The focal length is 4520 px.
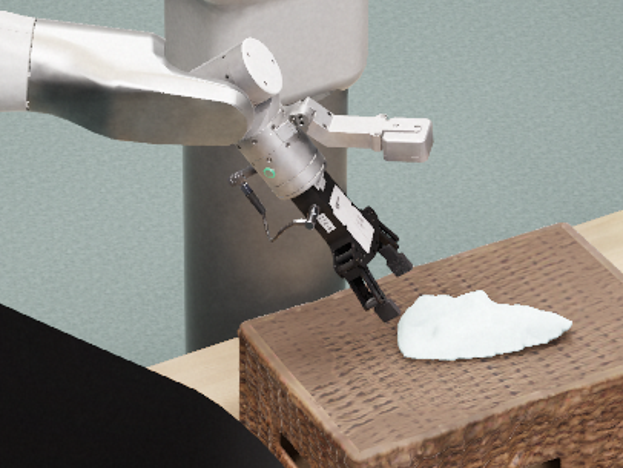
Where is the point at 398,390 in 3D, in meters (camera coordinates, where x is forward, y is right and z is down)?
(4.303, 0.082, 0.149)

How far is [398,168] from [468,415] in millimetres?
1746

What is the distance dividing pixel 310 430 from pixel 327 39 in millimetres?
440

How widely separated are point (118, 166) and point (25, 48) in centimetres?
188.8

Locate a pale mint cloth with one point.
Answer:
[451, 319]

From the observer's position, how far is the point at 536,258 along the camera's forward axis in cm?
449.4

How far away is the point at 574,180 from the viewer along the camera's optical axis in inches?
235.04

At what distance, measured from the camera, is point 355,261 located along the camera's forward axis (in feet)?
13.744

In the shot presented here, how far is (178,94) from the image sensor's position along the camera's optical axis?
409.0 cm

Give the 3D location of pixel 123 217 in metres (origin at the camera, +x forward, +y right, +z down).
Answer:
(5.895, -0.245, -0.022)

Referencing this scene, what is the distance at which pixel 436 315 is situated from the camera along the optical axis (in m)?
4.367

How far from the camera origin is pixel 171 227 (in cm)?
587.3

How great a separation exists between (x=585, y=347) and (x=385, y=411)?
221mm

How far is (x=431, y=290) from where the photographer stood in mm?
4446

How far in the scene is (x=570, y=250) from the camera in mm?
4506
